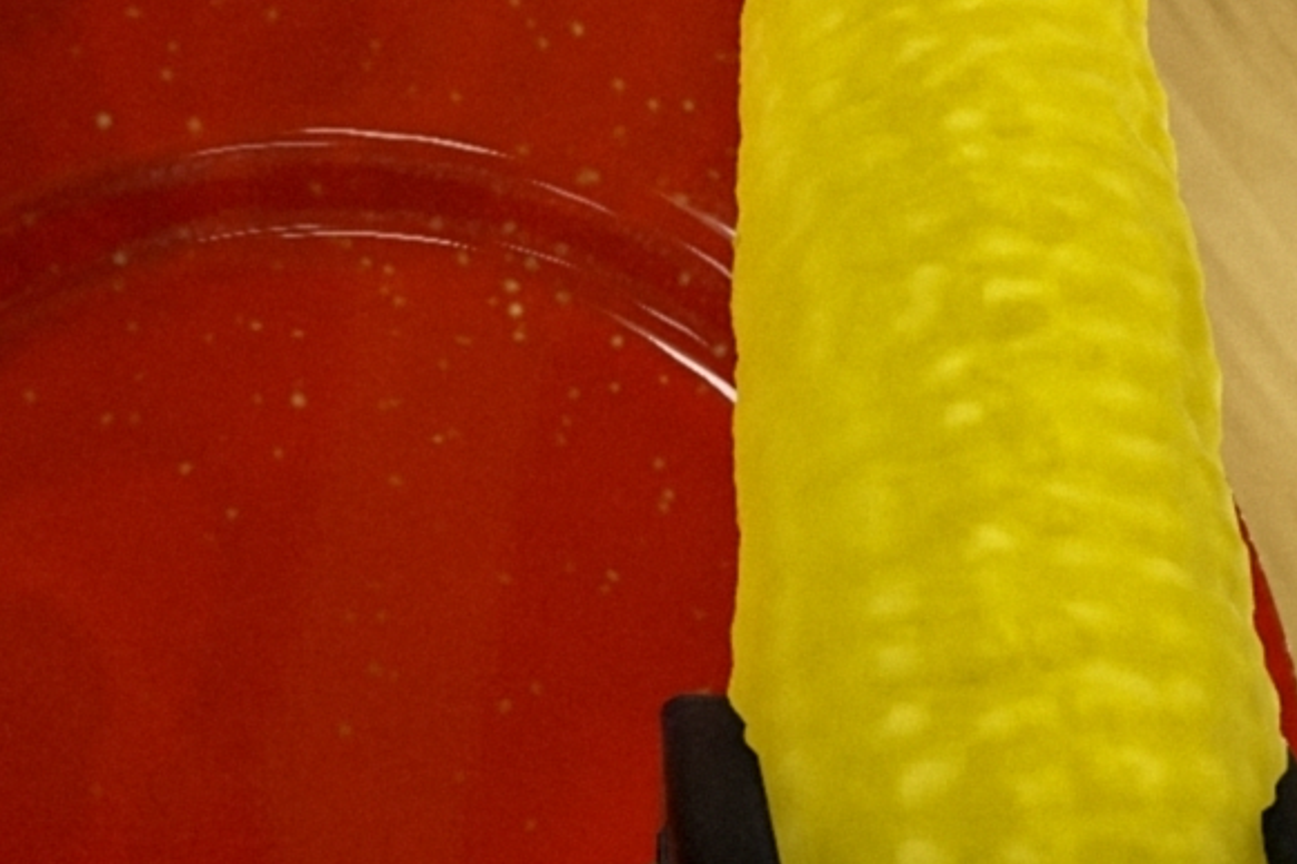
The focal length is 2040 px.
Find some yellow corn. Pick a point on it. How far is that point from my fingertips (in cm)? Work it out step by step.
Where the fingertips would meet: at (957, 805), depth ≈ 16.9 cm
Yellow corn: at (932, 737), depth ≈ 14.3 cm
Forward = object depth - fingertip depth = 14.3 - 16.9 = -2.6 cm
Right of the fingertips ≈ -0.6 cm
Down from the fingertips ≈ -1.2 cm
Straight-line distance = √(forward² + right² + down²) = √((-2.6)² + (-0.6)² + (-1.2)²) = 2.9 cm
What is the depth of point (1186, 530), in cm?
15.4
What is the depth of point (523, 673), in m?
0.267
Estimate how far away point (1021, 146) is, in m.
0.170
